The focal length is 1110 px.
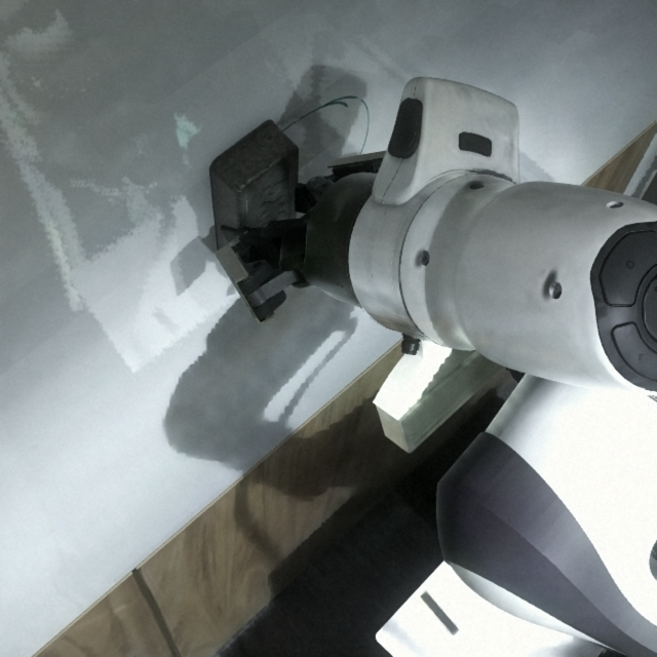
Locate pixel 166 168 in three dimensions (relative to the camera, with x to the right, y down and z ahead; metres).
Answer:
(-0.093, -0.092, 0.641)

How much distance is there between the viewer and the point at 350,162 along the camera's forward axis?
27.61 inches

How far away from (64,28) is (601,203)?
0.243 m

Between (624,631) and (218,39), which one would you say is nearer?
(624,631)

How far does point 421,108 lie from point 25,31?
0.631ft

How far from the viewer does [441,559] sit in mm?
2135

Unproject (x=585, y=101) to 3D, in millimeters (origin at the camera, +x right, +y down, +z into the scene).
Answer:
(272, -240, 1177)

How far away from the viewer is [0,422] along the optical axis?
2.368 ft

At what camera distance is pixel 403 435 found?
61.4 centimetres

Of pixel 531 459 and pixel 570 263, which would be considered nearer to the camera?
pixel 570 263

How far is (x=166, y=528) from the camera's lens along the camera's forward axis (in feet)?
3.919

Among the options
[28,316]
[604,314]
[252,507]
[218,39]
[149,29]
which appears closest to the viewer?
[604,314]

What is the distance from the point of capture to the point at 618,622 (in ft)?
1.647

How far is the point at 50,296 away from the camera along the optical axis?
2.134ft

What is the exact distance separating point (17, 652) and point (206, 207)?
0.623 metres

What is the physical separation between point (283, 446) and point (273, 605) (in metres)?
0.863

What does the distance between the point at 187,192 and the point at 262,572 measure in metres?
1.226

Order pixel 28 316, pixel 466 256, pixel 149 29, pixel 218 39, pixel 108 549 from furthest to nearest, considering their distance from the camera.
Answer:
pixel 108 549
pixel 28 316
pixel 218 39
pixel 149 29
pixel 466 256

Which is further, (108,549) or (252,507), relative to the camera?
(252,507)

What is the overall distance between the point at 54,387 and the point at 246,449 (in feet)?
1.555

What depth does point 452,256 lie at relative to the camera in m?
0.502

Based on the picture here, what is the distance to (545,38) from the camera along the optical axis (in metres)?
0.947

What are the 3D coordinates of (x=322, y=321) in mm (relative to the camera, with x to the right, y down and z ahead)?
(-5, -6, 1068)
